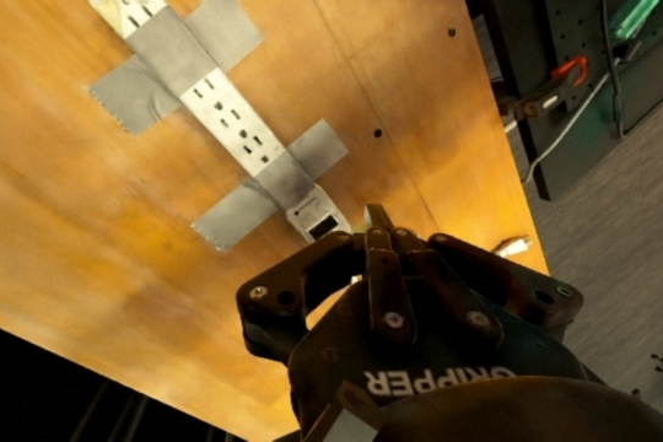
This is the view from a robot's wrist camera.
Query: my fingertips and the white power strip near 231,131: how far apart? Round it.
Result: 6 inches
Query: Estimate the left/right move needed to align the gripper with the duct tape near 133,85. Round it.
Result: left: 8 inches
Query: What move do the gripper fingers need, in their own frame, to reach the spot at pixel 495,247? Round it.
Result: right: 9 inches, down: 6 inches, forward: 6 inches
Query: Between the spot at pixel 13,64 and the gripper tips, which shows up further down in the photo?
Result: the gripper tips
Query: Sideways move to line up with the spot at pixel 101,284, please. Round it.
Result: left: 11 inches
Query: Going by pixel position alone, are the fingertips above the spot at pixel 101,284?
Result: yes
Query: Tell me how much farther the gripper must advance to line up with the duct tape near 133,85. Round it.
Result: 4 inches
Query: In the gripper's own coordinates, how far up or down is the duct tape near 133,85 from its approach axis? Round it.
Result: up: 3 inches
